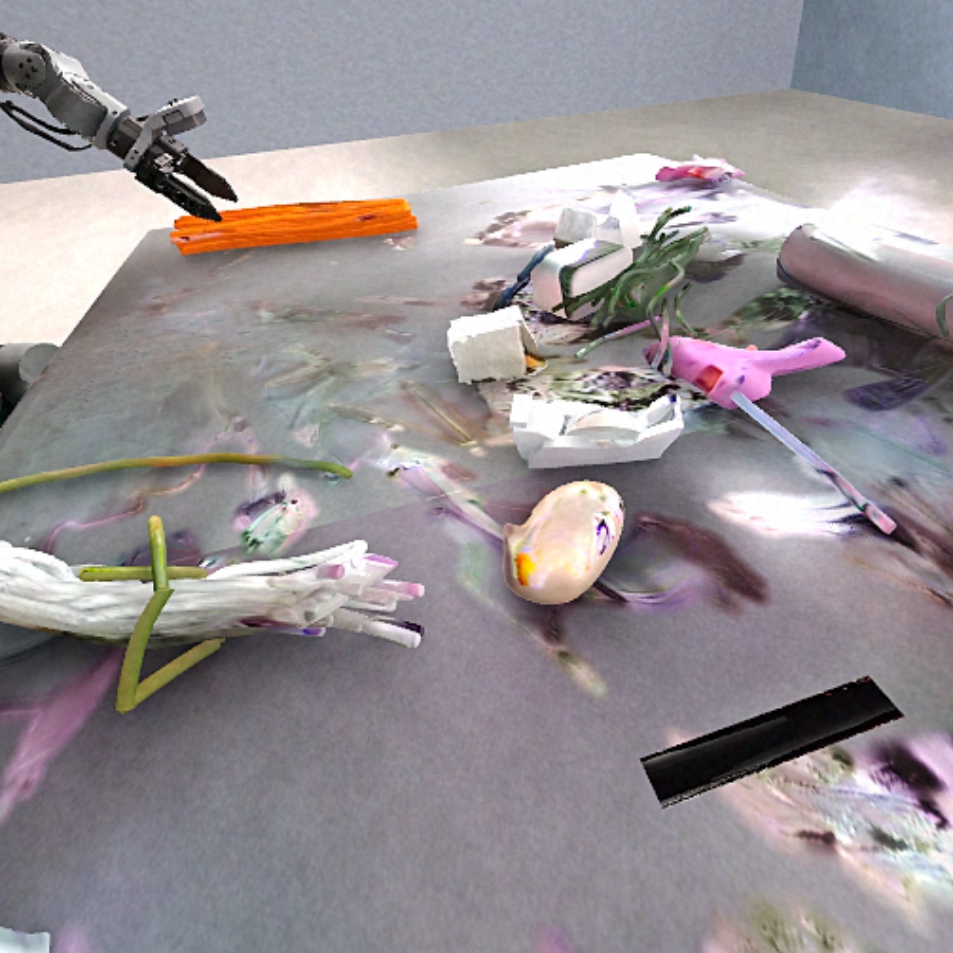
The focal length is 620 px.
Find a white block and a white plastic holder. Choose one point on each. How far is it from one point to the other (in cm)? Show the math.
White block: pixel (470, 340), depth ~ 49.0 cm
White plastic holder: pixel (573, 429), depth ~ 39.5 cm
Offset across the image ~ 9.9 cm
Depth offset = 49.0 - 39.5 = 9.5 cm
Total distance = sqrt(offset across the image**2 + depth offset**2) = sqrt(9.9**2 + 9.5**2) = 13.7 cm
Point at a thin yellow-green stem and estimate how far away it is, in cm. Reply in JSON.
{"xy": [0, 485], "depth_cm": 42.2}
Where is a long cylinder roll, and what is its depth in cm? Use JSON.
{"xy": [872, 281], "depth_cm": 52.2}
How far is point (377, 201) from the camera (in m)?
0.824
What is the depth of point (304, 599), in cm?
29.4
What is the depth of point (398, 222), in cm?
81.8
